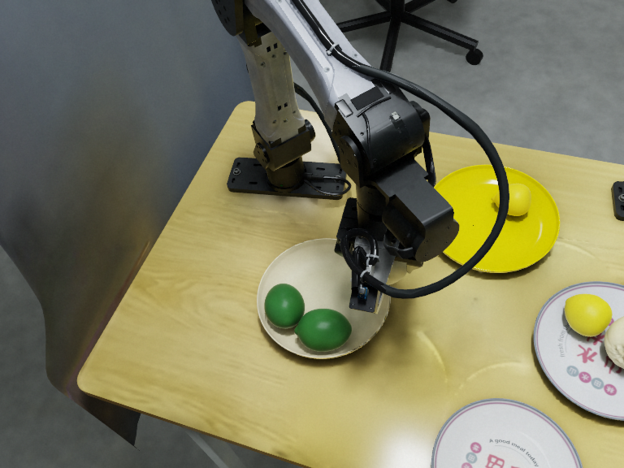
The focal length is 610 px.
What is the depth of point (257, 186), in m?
1.035
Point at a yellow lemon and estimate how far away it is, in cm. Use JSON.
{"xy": [583, 315], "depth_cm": 80.4}
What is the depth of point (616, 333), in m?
0.778
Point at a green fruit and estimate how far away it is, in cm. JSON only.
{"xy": [315, 331], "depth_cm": 82.1}
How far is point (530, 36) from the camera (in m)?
2.268
